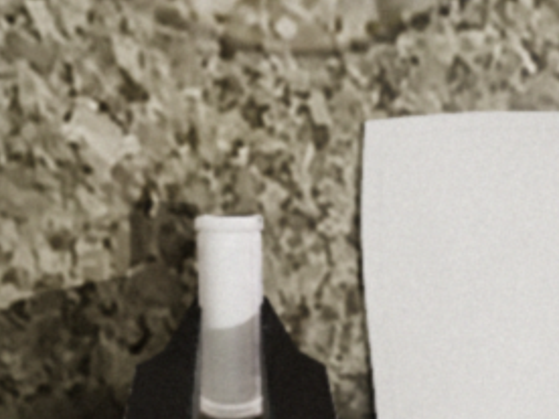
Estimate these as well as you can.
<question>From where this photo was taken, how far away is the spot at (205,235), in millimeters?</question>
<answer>131 mm.</answer>
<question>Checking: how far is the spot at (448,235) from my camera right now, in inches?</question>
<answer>6.7 in.</answer>
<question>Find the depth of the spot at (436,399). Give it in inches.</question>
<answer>6.7 in.</answer>
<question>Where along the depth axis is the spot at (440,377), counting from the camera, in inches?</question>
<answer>6.7 in.</answer>
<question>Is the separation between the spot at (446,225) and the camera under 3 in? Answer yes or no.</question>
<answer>No.</answer>
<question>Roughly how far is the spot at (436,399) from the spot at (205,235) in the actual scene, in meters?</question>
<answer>0.097 m.</answer>
